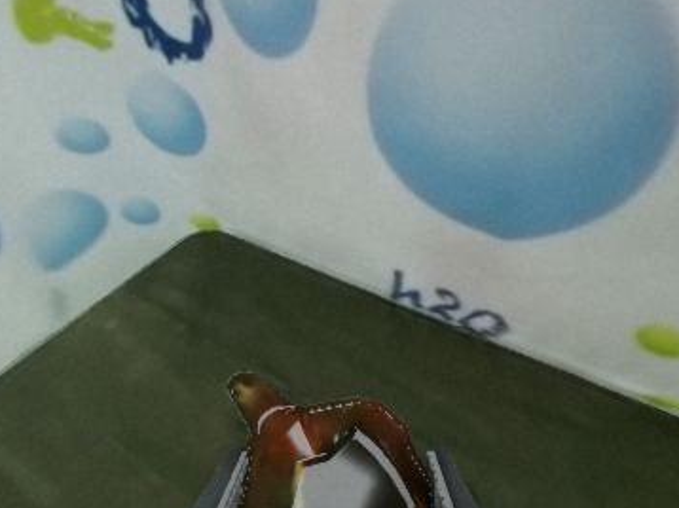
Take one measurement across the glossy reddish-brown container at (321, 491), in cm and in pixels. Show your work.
Physical span ≈ 7.0 cm
Edge pixels: (244, 478), (430, 482)
Span in pixels = sqrt((430 - 244)^2 + (482 - 478)^2) = 186 px
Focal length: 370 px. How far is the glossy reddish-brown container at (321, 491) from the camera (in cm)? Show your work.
Depth = focal length * physical span / span in pixels = 370 * 7.0 / 186 = 13.9 cm
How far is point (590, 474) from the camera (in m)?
0.190
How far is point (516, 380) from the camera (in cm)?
23.0
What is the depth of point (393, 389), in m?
0.224
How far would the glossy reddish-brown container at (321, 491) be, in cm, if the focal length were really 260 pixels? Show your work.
Depth = focal length * physical span / span in pixels = 260 * 7.0 / 186 = 9.8 cm
